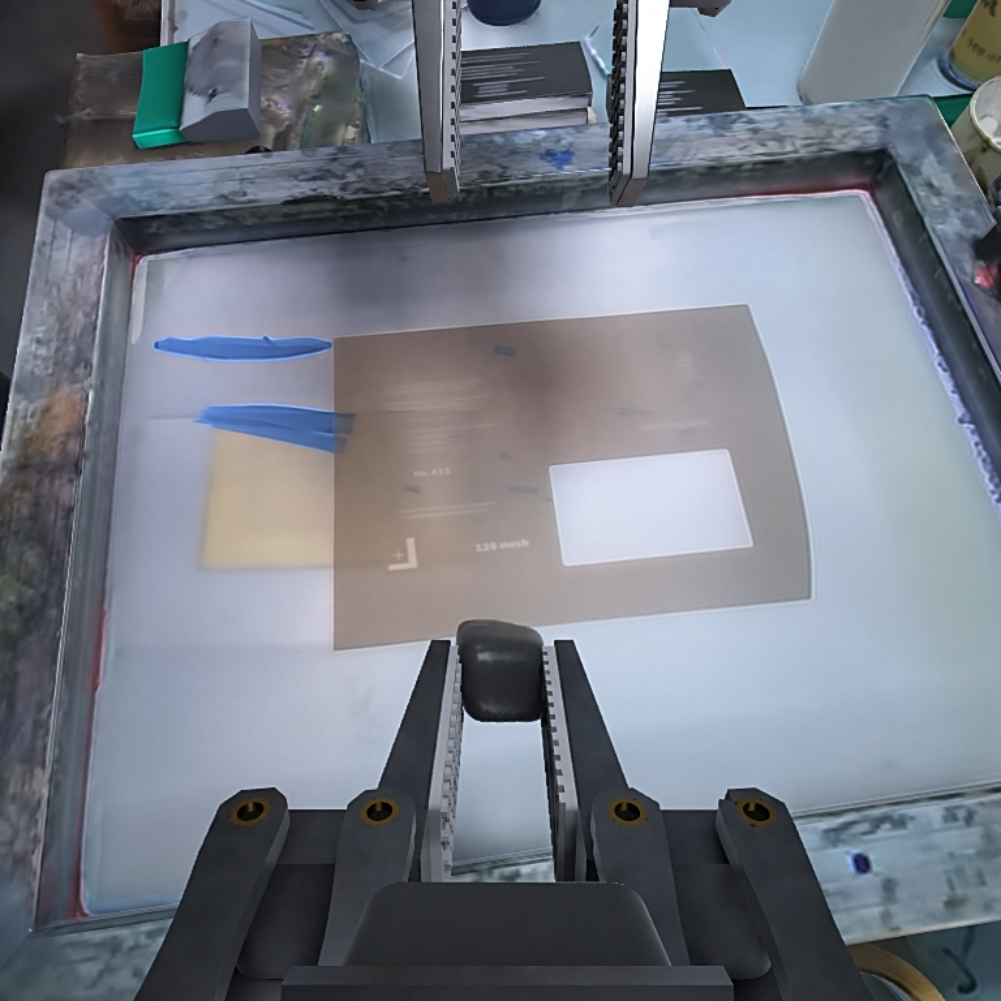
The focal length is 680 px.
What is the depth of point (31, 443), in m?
0.306
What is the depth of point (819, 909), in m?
0.090
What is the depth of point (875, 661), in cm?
29.8
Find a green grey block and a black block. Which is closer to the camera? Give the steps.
Green grey block: pixel (187, 77), depth ≈ 47.2 cm
Black block: pixel (489, 670), depth ≈ 15.9 cm
Depths: 15.9 < 47.2
Answer: black block
